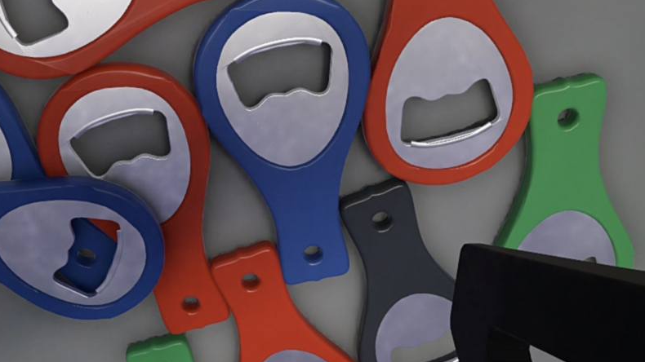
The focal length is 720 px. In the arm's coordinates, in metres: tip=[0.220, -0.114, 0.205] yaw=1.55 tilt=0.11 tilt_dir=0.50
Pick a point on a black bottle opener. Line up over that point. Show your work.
Black bottle opener: pixel (411, 288)
Spot straight below the gripper: (190, 59)
Error right in the picture ≈ 0.072 m
Error up in the picture ≈ -0.077 m
Picture right, in the arm's axes = (cos(yaw), sin(yaw)) = (cos(1.55), sin(1.55)) = (0.021, 1.000)
Picture up, in the arm's axes = (-sin(yaw), cos(yaw)) = (-1.000, 0.021)
Move = error right × picture right + error up × picture up = 0.072 × (0.021, 1.000) + (-0.077) × (-1.000, 0.021) = (0.079, 0.070) m
New position = tip + move = (0.220, -0.114) + (0.079, 0.070) = (0.299, -0.044) m
Distance to move = √(0.079² + 0.070²) = 0.106 m
Lined up before moving (within 0.02 m)? 0.106 ≥ 0.02, so no
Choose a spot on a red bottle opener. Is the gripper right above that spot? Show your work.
Red bottle opener: pixel (171, 183)
Spot straight below the gripper: (190, 59)
Error right in the picture ≈ -0.006 m
Error up in the picture ≈ -0.036 m
Picture right, in the arm's axes = (cos(yaw), sin(yaw)) = (cos(1.55), sin(1.55)) = (0.021, 1.000)
Picture up, in the arm's axes = (-sin(yaw), cos(yaw)) = (-1.000, 0.021)
Move = error right × picture right + error up × picture up = -0.006 × (0.021, 1.000) + (-0.036) × (-1.000, 0.021) = (0.036, -0.007) m
New position = tip + move = (0.220, -0.114) + (0.036, -0.007) = (0.256, -0.121) m
Distance to move = √(0.036² + (-0.007)²) = 0.037 m
Lined up (within 0.02 m)? 0.037 ≥ 0.02, so no
